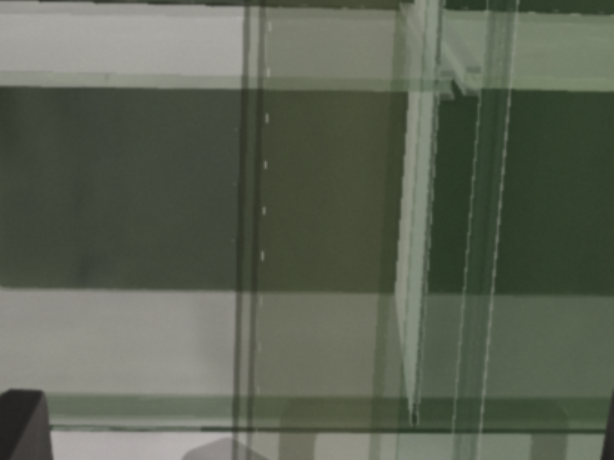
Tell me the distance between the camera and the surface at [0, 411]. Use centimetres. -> Somewhere near 10.6 centimeters.
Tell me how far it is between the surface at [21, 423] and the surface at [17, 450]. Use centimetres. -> 0.3 centimeters
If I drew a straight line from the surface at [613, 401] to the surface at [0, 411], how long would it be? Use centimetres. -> 4.4 centimeters or so.
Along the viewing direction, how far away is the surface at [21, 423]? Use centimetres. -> It's roughly 10.5 centimeters from the lens.
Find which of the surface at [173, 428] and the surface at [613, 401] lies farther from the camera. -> The surface at [173, 428] lies farther out.
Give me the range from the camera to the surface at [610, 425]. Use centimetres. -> Around 11.0 centimeters.
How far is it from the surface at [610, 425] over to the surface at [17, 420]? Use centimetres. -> It's about 4.2 centimeters.
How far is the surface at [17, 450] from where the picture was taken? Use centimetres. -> Estimated at 10.2 centimeters.
